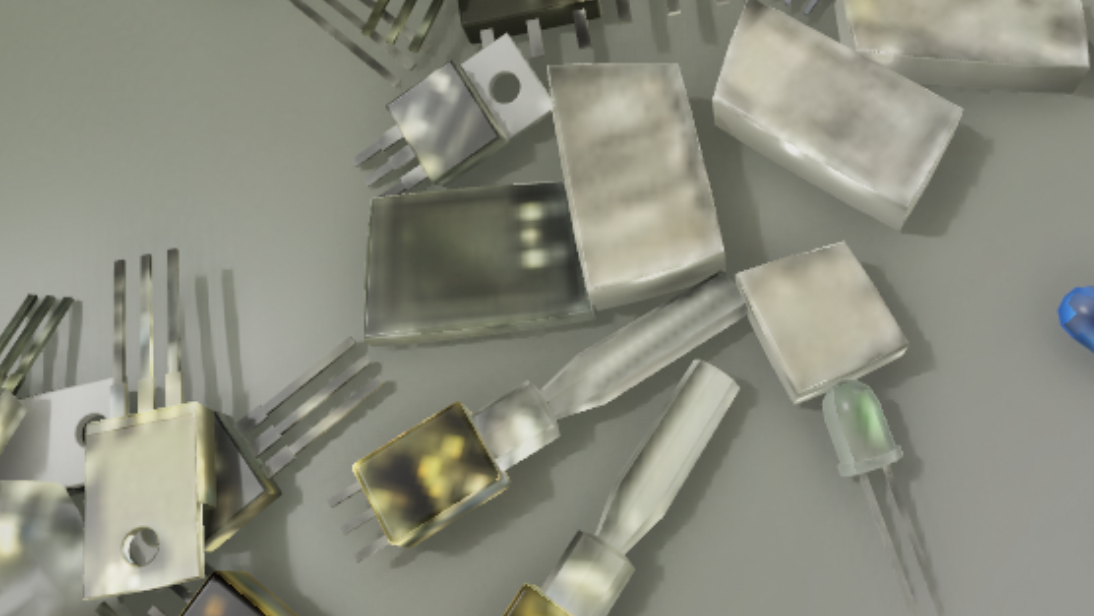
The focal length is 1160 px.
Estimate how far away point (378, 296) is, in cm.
12.3
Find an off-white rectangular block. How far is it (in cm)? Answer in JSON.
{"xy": [648, 197], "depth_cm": 11.8}
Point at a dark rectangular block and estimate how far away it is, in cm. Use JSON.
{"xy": [469, 280], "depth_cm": 12.2}
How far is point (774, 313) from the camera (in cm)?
11.4
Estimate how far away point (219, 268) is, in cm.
13.0
